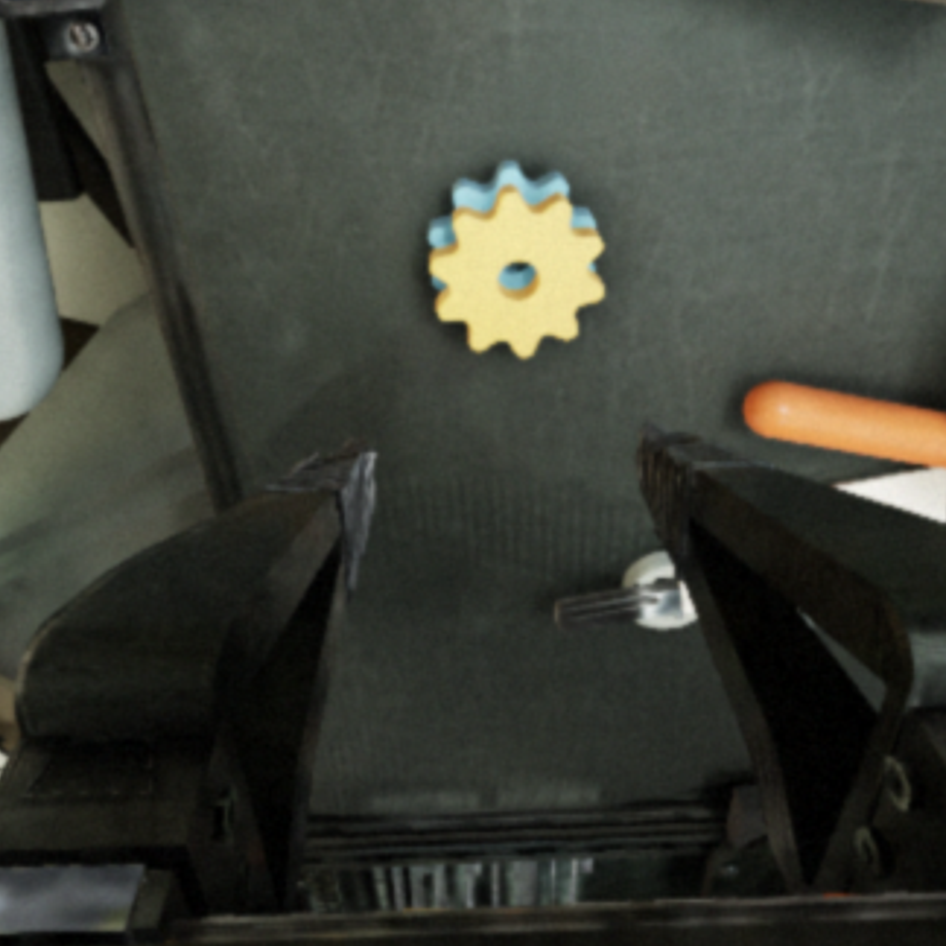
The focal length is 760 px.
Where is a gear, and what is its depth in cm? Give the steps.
Pixel: (465, 194)
Endpoints: (452, 193), (563, 175)
Size in the image = √((563 − 452)² + (193 − 175)²) = 112 px
Physical size ≈ 3.3 cm
Depth = focal length × physical size ÷ size in the image = 760 × 3.3 ÷ 112 = 22.4 cm
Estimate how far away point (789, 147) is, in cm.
22.7
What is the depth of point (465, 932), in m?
0.061
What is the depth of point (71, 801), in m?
0.068
